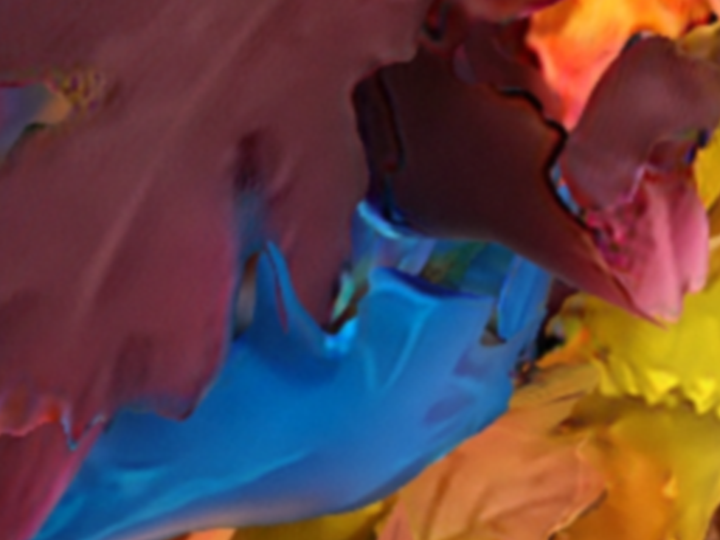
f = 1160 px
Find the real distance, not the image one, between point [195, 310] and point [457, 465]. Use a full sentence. The actual distance between point [195, 310] and point [457, 465] is close to 0.169 m.
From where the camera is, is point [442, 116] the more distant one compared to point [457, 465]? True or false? False.
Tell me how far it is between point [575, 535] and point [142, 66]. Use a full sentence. Measured in 3D, the distance from point [575, 535] to point [142, 66] is 0.244 m.
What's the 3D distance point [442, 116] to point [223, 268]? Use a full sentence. The estimated distance from point [223, 268] to point [442, 116] is 0.045 m.
